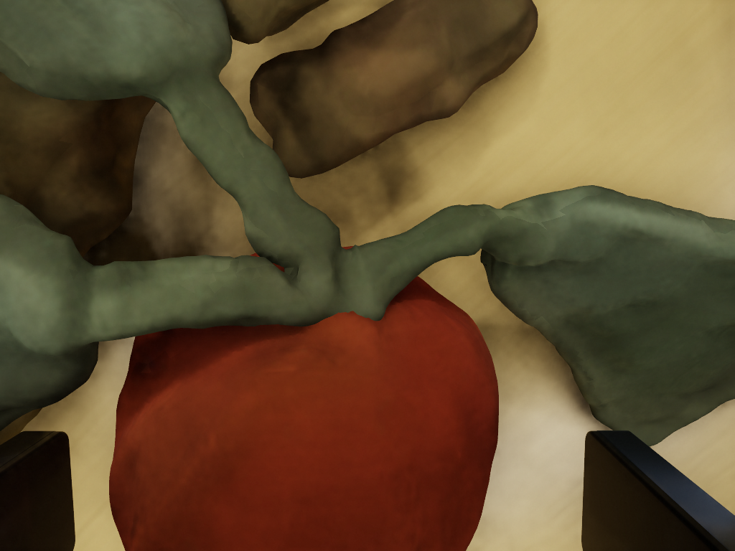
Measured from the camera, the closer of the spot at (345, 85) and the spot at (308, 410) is the spot at (308, 410).
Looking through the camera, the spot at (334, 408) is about 78 millimeters away.
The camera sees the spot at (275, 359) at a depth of 80 millimeters.
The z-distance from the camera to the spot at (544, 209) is 98 millimeters.
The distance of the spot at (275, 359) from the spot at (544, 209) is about 52 millimeters.
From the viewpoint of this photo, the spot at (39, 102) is 93 millimeters away.
